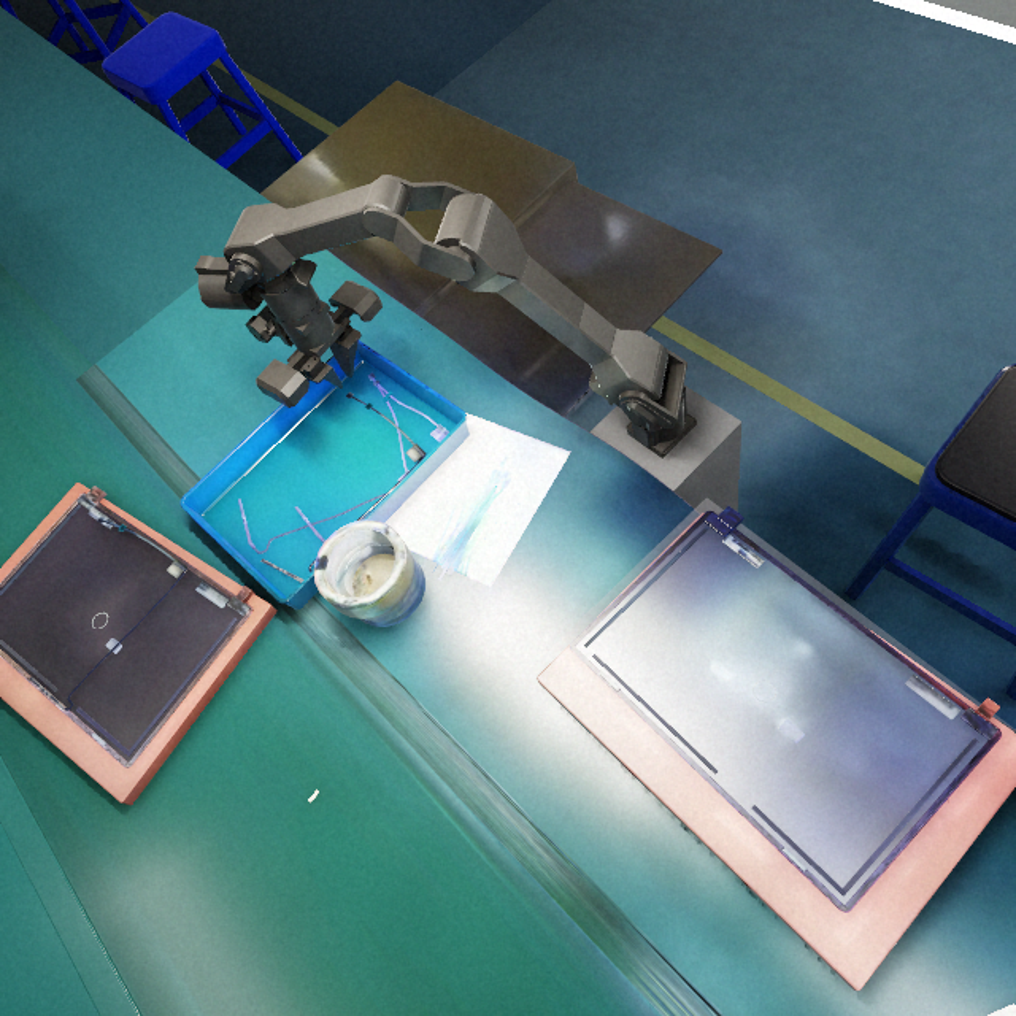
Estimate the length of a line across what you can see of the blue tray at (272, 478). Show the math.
Real size ≈ 34.1 cm
Opposite edges: (235, 560), (414, 377)
Apparent size = √((414 - 235)² + (560 - 377)²) = 256 px
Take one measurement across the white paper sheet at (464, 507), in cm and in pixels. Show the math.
Real size ≈ 20.6 cm
Opposite edges: (433, 561), (511, 430)
Apparent size = √((511 - 433)² + (561 - 430)²) = 152 px
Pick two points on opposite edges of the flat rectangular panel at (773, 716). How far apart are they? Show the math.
Real size ≈ 25.6 cm
Opposite edges: (698, 795), (869, 619)
Apparent size = √((869 - 698)² + (795 - 619)²) = 245 px
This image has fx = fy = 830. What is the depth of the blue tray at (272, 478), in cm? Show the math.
Depth = focal length · real size / apparent size = 830 · 34.1 / 256 = 110.6 cm
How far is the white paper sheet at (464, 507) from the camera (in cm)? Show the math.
Depth = focal length · real size / apparent size = 830 · 20.6 / 152 = 112.5 cm
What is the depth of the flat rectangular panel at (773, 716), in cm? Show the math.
Depth = focal length · real size / apparent size = 830 · 25.6 / 245 = 86.7 cm
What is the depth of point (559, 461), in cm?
106.2
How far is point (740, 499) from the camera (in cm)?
179.6
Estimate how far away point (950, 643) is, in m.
1.563
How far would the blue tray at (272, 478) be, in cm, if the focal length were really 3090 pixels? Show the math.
Depth = focal length · real size / apparent size = 3090 · 34.1 / 256 = 411.6 cm
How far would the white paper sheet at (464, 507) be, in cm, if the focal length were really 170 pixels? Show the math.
Depth = focal length · real size / apparent size = 170 · 20.6 / 152 = 23.0 cm
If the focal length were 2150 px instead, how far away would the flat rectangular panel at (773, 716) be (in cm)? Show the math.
Depth = focal length · real size / apparent size = 2150 · 25.6 / 245 = 224.7 cm
